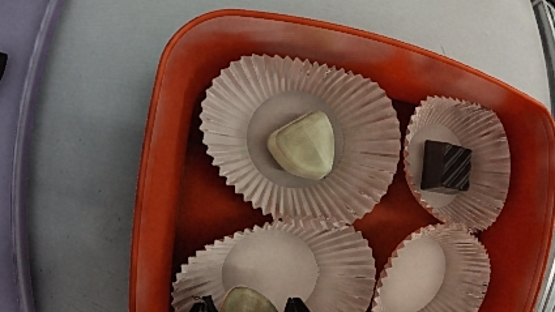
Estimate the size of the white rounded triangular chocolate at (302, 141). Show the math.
Real size: about 2.7 cm
Edges: (291, 121), (323, 177)
Size in pixels = sqrt((323 - 291)^2 + (177 - 121)^2) = 64 px
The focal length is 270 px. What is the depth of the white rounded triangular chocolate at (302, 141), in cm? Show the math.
Depth = focal length * real size / size in pixels = 270 * 2.7 / 64 = 11.4 cm
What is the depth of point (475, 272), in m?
0.104
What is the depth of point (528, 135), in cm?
9.1
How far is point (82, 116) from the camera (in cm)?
13.5
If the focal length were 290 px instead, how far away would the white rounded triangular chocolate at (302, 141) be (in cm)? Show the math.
Depth = focal length * real size / size in pixels = 290 * 2.7 / 64 = 12.2 cm
